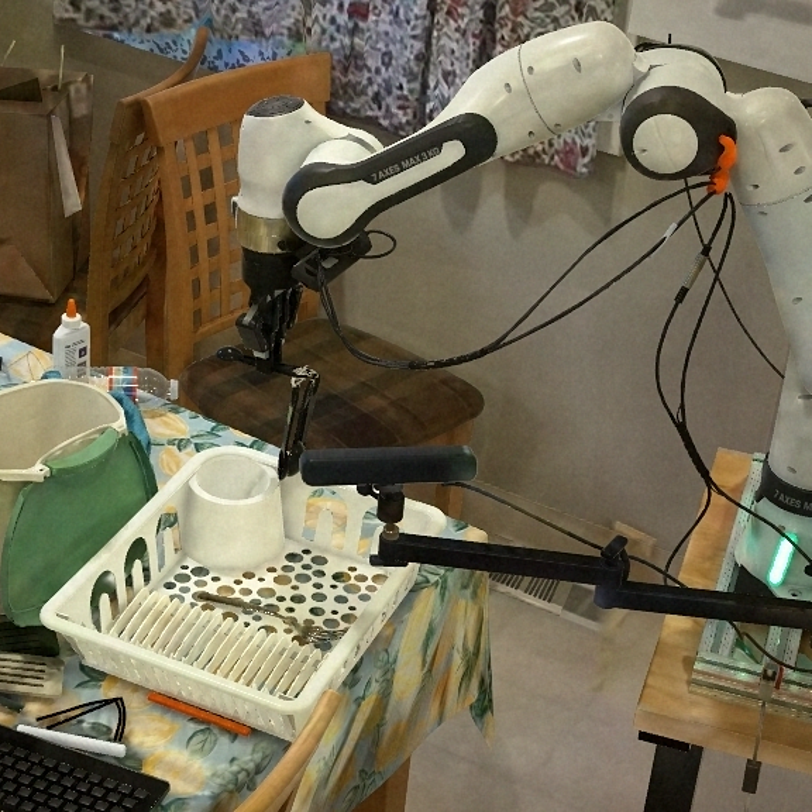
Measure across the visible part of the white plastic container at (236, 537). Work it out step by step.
Actual size ~ 33.3 cm
Edges: (136, 513), (350, 671)
Size in pixels = sqrt((350 - 136)**2 + (671 - 513)**2) = 266 px
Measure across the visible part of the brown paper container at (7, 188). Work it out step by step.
Actual size ~ 44.5 cm
Edges: (16, 298), (22, 67)
Size in pixels = sqrt((22 - 16)**2 + (298 - 67)**2) = 231 px
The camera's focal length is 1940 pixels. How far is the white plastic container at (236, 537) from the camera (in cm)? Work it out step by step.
Distance = focal length * actual size / size in pixels = 1940 * 33.3 / 266 = 242.9 cm
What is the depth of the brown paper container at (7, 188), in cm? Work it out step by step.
Distance = focal length * actual size / size in pixels = 1940 * 44.5 / 231 = 373.7 cm
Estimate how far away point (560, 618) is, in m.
3.71
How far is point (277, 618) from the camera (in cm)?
244.3
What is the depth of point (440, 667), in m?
2.64
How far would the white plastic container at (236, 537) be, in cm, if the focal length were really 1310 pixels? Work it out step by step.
Distance = focal length * actual size / size in pixels = 1310 * 33.3 / 266 = 164.0 cm
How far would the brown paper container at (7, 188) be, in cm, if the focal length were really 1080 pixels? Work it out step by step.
Distance = focal length * actual size / size in pixels = 1080 * 44.5 / 231 = 208.1 cm
